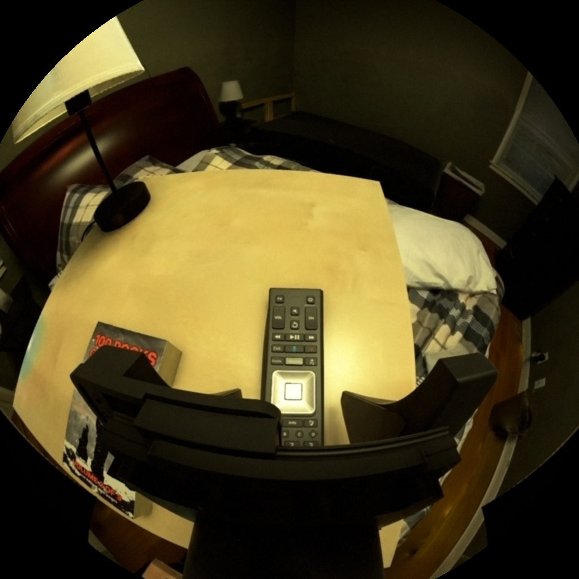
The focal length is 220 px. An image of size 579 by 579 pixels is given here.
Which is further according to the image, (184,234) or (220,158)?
(220,158)

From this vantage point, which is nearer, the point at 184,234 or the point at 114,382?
the point at 114,382

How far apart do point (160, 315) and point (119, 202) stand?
263mm

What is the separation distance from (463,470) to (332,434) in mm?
1654

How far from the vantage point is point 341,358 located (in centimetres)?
19.2

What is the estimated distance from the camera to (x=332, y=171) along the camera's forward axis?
1.555 m

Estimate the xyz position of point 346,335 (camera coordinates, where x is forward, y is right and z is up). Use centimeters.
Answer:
(20.5, 5.5, -4.3)

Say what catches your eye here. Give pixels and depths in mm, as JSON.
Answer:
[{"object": "table lamp", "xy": [126, 196], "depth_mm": 307}, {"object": "waste bin", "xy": [506, 420], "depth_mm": 764}]

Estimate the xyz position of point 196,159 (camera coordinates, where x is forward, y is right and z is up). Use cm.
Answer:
(125.6, -63.5, 88.6)

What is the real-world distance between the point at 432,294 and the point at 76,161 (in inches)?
73.65

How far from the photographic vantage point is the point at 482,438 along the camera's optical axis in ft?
2.883

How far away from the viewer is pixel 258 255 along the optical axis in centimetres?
25.9

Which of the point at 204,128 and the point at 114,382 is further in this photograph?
the point at 204,128

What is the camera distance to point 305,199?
1.054 ft

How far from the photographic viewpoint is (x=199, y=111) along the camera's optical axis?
1.150 metres

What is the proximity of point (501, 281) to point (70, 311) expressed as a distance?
4.543ft

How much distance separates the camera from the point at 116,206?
0.292 m

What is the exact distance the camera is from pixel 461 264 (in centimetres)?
69.1
